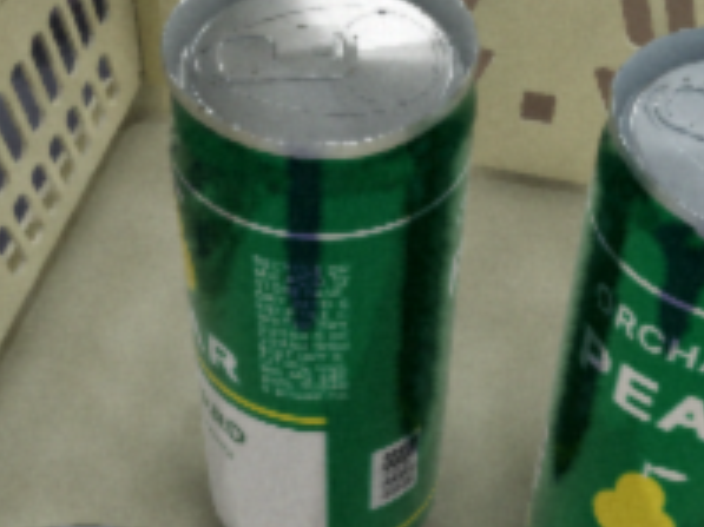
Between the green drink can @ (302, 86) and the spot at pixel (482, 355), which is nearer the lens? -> the green drink can @ (302, 86)
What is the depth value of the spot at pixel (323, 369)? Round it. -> 24cm
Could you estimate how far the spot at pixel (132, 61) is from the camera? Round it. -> 39cm
